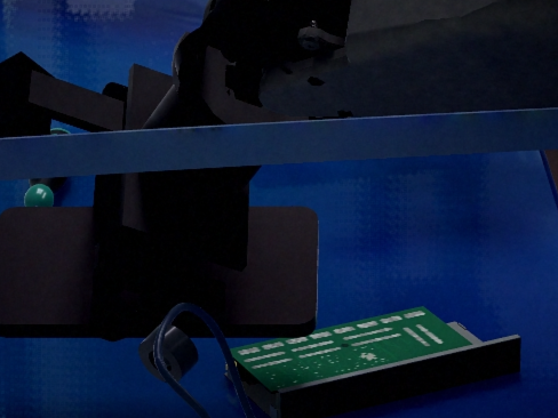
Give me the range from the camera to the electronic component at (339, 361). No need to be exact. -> 1.4 m
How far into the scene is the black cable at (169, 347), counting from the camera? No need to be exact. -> 1.1 m
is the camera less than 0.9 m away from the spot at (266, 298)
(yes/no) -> No
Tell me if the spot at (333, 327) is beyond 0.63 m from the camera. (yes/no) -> Yes
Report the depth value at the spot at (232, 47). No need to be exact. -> 1.2 m
